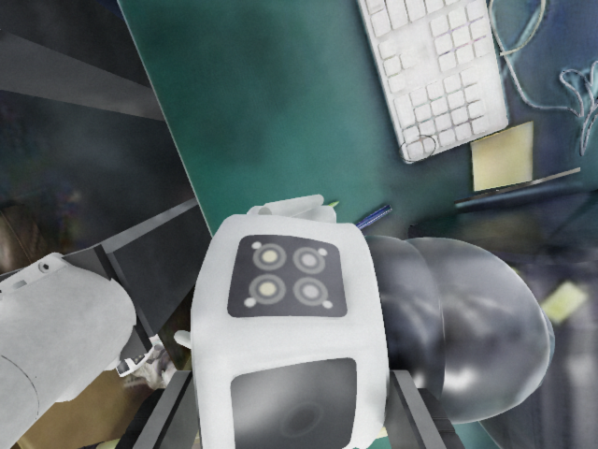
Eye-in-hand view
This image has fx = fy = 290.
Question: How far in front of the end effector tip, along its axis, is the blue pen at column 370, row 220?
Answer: 27.6 cm or so.

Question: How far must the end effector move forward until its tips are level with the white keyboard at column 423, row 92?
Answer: Looks like 27.0 cm.

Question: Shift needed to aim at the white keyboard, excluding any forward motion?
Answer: Shift it 14.4 cm right and 14.4 cm up.

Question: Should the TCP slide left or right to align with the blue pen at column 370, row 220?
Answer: Hmm, right.

